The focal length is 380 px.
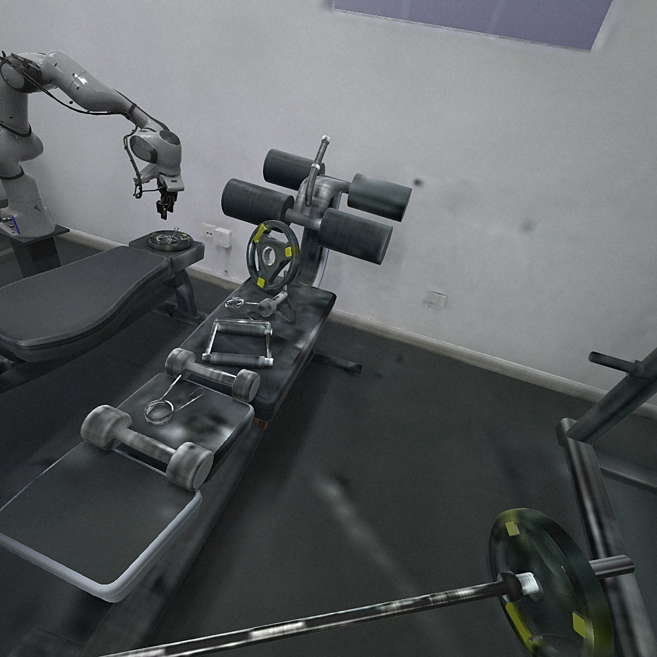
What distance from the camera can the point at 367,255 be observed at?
1.361 metres

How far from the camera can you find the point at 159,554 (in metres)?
0.700

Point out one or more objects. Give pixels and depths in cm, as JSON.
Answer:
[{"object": "metal dumbbell", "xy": [114, 426], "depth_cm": 77.6}, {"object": "rowing handle", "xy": [245, 328], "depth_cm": 117.9}, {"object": "weight plate", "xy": [261, 237], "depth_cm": 140.9}, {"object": "gym equipment", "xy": [270, 303], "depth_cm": 125.7}]

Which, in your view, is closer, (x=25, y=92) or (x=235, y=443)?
(x=235, y=443)

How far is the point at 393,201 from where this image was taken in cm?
156.5

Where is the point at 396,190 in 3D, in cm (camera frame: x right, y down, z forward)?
(28.0, -57.0, 156.5)

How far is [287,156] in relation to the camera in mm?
1648

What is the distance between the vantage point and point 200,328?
1180 millimetres

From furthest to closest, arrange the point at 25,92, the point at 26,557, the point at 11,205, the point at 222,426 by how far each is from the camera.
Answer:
the point at 11,205 → the point at 25,92 → the point at 222,426 → the point at 26,557

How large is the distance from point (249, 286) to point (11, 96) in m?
1.025

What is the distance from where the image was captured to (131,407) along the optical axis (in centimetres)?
89.9

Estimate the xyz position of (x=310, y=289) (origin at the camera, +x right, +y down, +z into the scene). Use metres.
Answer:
(-0.073, -0.158, 1.515)

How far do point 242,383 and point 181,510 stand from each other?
306 millimetres

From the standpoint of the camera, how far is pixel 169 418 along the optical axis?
0.877 m

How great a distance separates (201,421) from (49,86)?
4.301 feet

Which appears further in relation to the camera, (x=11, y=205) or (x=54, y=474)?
(x=11, y=205)

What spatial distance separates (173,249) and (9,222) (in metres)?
0.655

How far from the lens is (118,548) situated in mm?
652
